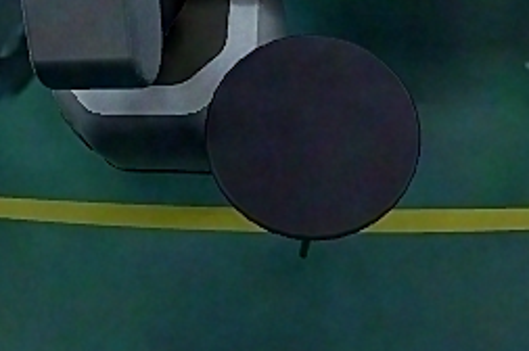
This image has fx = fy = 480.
Edge to edge, the stool at x=333, y=115 spans 31.2 centimetres.
The z-distance from the camera to the stool at x=333, y=115 is 69.3 centimetres.
